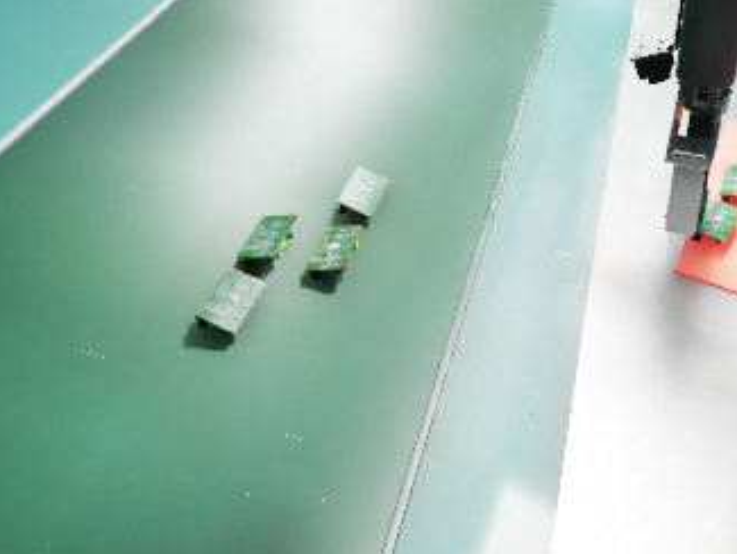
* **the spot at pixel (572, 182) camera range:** 35.7 inches
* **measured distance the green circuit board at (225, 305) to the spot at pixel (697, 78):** 13.7 inches
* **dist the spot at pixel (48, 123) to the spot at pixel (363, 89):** 11.3 inches
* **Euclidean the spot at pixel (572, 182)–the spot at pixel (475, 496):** 14.4 inches
